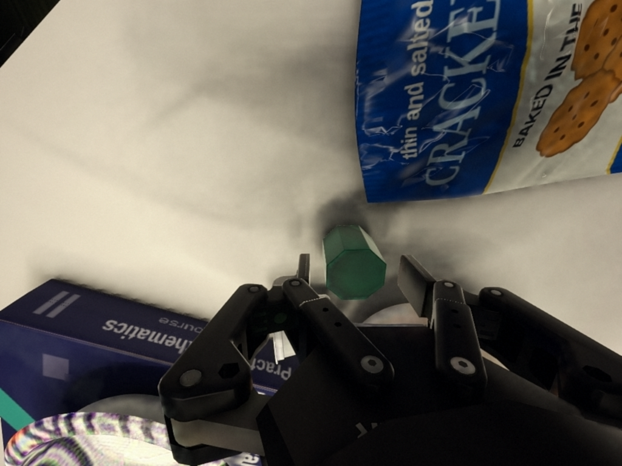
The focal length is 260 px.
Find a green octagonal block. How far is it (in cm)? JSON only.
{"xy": [364, 266], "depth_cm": 15.9}
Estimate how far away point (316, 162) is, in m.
0.172
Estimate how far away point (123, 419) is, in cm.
15.0
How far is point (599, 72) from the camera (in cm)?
12.2
